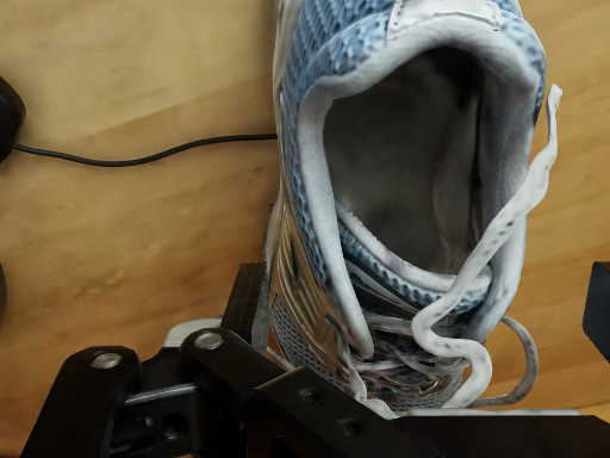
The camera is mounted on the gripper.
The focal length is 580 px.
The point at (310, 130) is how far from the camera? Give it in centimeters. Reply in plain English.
That's 16.5 centimeters.

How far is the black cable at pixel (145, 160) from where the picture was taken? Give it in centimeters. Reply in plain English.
26.7 centimeters from the camera.

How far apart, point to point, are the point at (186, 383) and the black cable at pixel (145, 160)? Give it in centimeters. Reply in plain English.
They're about 17.8 centimeters apart.

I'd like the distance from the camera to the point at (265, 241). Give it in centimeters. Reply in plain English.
29.4 centimeters, roughly.

